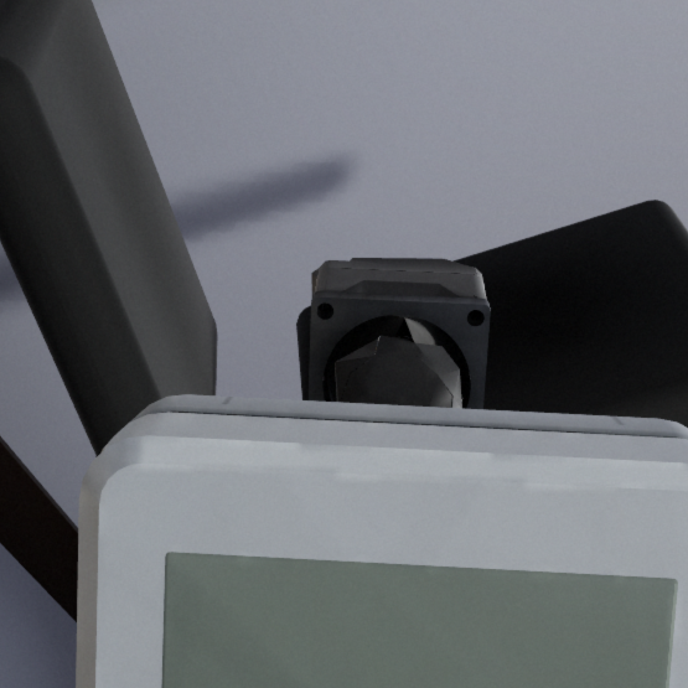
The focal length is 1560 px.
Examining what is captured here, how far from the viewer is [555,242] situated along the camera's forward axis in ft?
4.979

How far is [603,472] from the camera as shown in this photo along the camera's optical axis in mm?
107

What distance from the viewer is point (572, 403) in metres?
1.233

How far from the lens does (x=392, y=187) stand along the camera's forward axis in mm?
1953

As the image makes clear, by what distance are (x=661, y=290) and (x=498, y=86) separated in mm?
559

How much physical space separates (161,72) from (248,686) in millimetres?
1660

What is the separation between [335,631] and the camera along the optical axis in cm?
10.8

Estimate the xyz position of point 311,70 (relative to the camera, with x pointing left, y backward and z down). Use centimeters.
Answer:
(3.6, -176.8, -30.4)

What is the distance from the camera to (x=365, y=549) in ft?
0.353

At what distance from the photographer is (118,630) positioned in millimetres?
109

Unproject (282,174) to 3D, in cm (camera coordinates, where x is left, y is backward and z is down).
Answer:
(7.4, -189.3, -20.2)

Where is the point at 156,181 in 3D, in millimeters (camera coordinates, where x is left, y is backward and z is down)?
(175, -1479, -151)

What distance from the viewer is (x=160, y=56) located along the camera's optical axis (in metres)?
1.708

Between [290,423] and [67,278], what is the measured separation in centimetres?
101.7

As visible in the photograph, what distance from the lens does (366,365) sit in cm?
21.2
